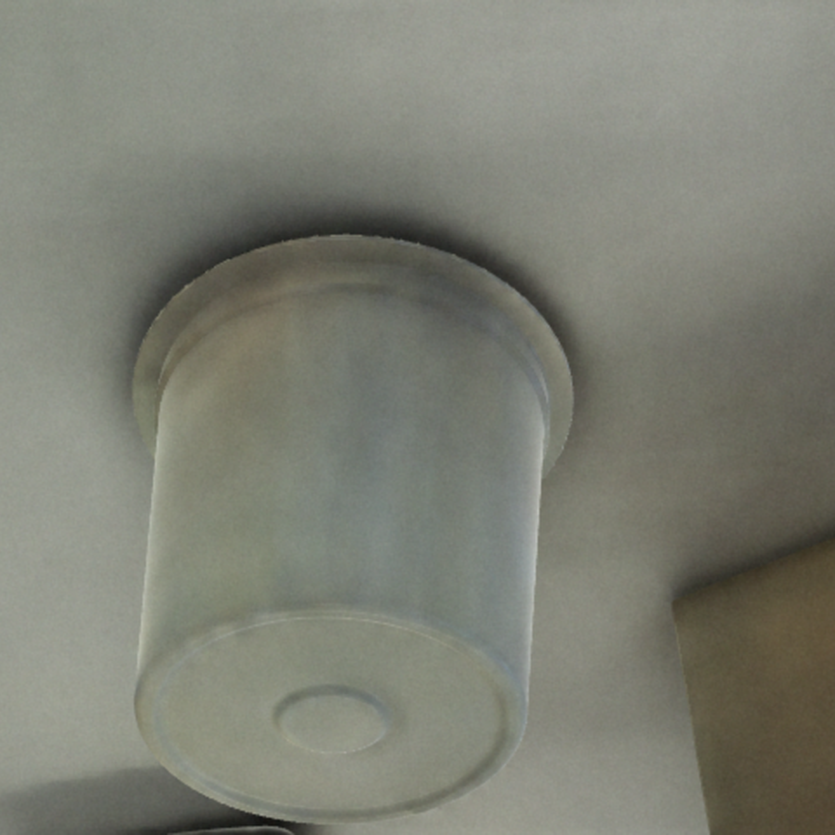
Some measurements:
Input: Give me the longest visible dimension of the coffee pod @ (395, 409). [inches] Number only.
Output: 2.4
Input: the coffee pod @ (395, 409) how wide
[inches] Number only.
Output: 1.5
